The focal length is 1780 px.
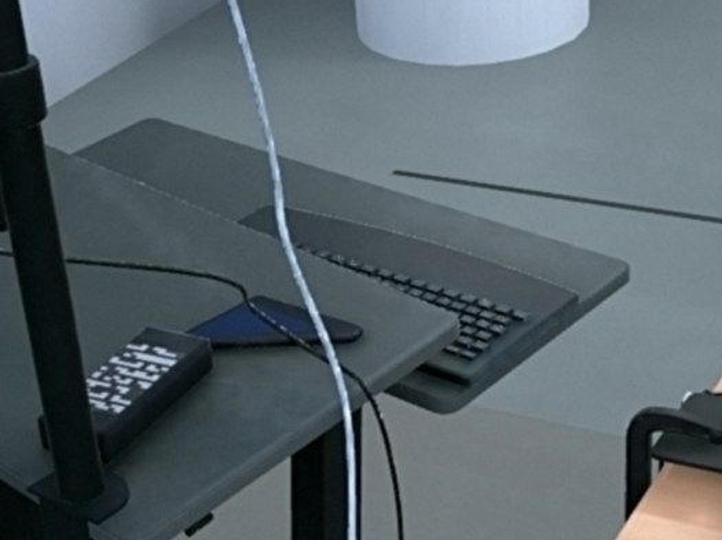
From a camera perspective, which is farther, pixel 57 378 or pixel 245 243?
pixel 245 243

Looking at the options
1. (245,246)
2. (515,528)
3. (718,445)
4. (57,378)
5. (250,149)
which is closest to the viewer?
(57,378)

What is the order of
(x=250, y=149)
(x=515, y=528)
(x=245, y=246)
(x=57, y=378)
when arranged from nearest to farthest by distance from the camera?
(x=57, y=378) < (x=245, y=246) < (x=250, y=149) < (x=515, y=528)

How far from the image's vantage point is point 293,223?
2.093 meters

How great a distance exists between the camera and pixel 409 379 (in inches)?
70.32

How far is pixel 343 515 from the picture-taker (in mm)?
1792

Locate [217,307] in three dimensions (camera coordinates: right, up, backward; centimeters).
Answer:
(-14.3, -3.7, -177.4)

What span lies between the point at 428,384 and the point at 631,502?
0.237 meters

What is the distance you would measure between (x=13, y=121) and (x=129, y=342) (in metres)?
0.387

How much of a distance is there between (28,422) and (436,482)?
1.693 metres

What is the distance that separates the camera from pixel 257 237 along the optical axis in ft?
6.259

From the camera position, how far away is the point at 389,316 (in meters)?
1.730

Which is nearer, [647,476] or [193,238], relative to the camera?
[647,476]

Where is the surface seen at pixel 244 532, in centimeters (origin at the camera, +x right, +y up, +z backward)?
(-20.7, -46.5, -313.9)

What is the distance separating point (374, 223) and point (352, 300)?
355 mm

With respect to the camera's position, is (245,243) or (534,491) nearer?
(245,243)

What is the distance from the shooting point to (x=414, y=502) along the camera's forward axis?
10.421ft

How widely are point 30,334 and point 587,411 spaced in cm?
211.2

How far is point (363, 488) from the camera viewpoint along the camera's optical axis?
3.228 m

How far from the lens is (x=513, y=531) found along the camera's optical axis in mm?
3075

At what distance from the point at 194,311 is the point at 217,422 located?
8.42 inches

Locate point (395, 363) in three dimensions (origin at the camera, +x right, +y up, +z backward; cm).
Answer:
(3.2, -8.7, -165.0)

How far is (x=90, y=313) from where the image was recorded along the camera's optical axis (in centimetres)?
178.2
